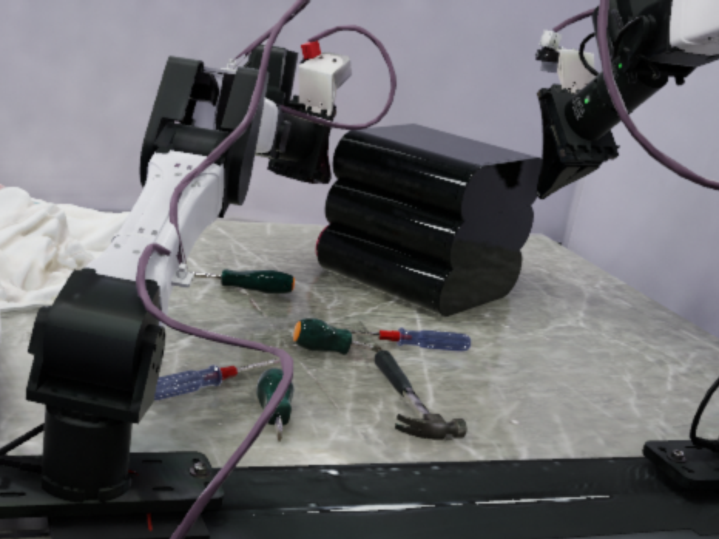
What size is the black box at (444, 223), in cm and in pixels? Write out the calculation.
True span: about 26.1 cm
Edges: (328, 192), (523, 245)
Apparent span = sqrt((523 - 328)^2 + (245 - 192)^2) = 202 px
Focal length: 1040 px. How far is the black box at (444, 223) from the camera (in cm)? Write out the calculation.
Depth = focal length * true span / apparent span = 1040 * 26.1 / 202 = 134.4 cm
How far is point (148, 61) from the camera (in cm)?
142.8
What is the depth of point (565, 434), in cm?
100.5
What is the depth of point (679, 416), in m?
1.082
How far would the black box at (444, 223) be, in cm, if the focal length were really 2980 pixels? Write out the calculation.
Depth = focal length * true span / apparent span = 2980 * 26.1 / 202 = 385.0 cm
